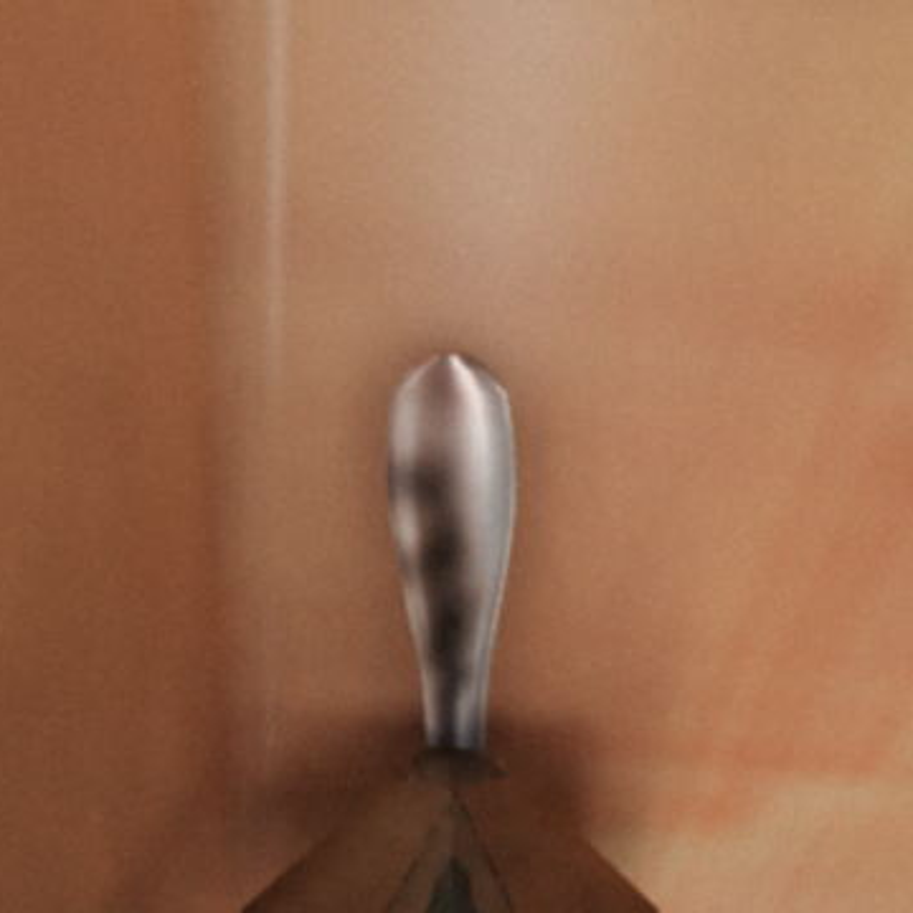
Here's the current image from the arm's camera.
Prompt: Set the gripper width for the steel fork: how wide is it, in cm? Digits only.
Response: 1.6

Prompt: For this image, determine the depth of the steel fork. Use cm. Digits only.
Response: 7.1

